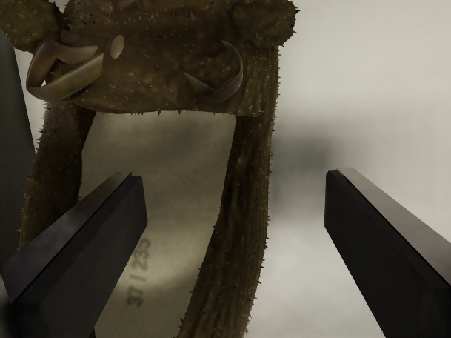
Required end-effector translation to the spot at pixel (x=4, y=47), in mm?
Answer:
131 millimetres left, 41 millimetres up, 111 millimetres forward
Required end-effector translation to the spot at pixel (x=323, y=35), in mm?
Answer:
49 millimetres right, 47 millimetres up, 99 millimetres forward
Required end-effector translation to the spot at pixel (x=193, y=21), in mm?
Answer:
12 millimetres left, 45 millimetres up, 25 millimetres forward
